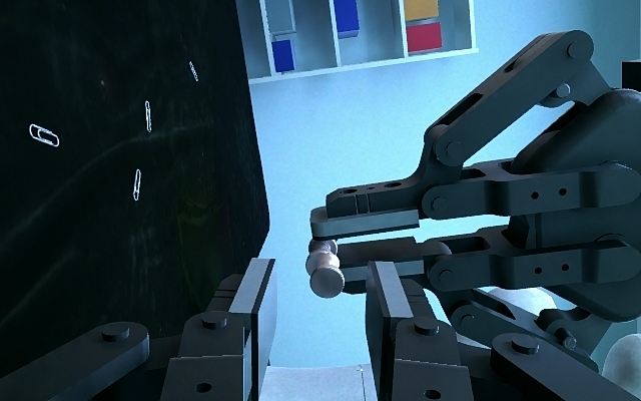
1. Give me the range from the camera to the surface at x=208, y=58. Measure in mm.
711 millimeters
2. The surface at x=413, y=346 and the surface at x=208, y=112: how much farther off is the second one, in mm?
568 millimeters
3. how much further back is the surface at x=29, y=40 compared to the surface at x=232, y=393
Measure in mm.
210 millimeters
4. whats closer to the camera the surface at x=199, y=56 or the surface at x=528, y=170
the surface at x=528, y=170
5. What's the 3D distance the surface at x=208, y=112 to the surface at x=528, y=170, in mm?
539 millimeters
